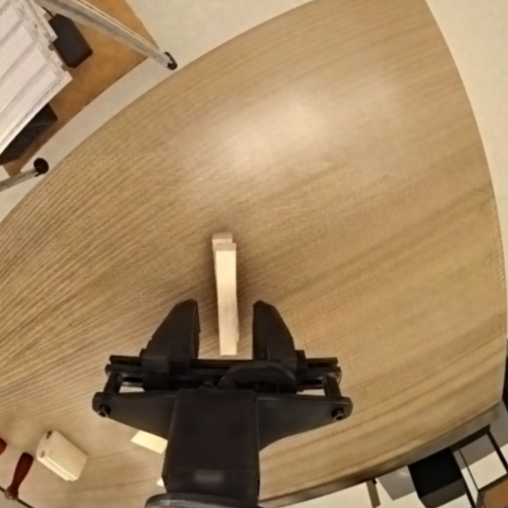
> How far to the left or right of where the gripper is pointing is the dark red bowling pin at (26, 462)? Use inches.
Approximately 10.5 inches left.
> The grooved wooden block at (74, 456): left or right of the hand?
I'd say left.
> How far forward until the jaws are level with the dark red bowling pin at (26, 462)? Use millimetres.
15 millimetres along the approach axis.
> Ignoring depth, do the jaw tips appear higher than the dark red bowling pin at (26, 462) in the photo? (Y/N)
Y.
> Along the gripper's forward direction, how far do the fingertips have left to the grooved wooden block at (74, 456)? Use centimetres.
About 1.6 centimetres along the axis.
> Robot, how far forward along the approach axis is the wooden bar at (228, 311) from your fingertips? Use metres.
About 0.009 metres.
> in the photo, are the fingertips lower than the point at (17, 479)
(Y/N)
N.
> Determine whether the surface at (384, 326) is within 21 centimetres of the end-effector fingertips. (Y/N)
Y
